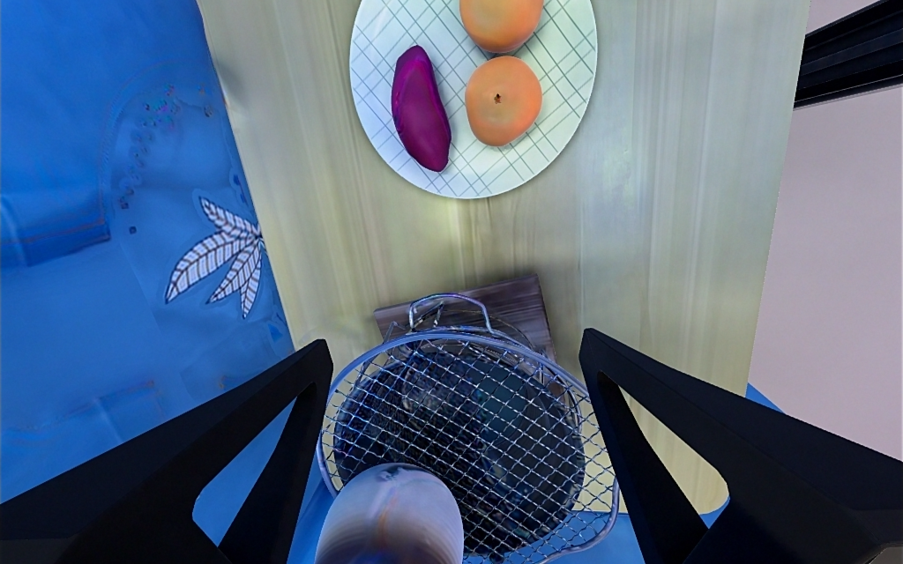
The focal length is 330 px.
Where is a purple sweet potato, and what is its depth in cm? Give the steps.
Location: (414, 95)
Opposite edges: (393, 118), (442, 104)
Size in the image = √((442 - 393)² + (118 - 104)²) = 51 px
Physical size ≈ 5.1 cm
Distance from the camera = focal length · physical size / size in the image = 330 · 5.1 / 51 = 33.0 cm
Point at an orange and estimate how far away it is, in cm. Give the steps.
Location: (498, 115)
Opposite edges: (465, 108), (542, 93)
Size in the image = √((542 - 465)² + (108 - 93)²) = 78 px
Physical size ≈ 7.1 cm
Distance from the camera = focal length · physical size / size in the image = 330 · 7.1 / 78 = 30.0 cm
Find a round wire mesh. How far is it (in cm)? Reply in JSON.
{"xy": [324, 473], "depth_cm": 30.4}
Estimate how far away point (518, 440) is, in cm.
39.3
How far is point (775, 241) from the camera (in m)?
1.02
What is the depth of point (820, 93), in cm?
46.9
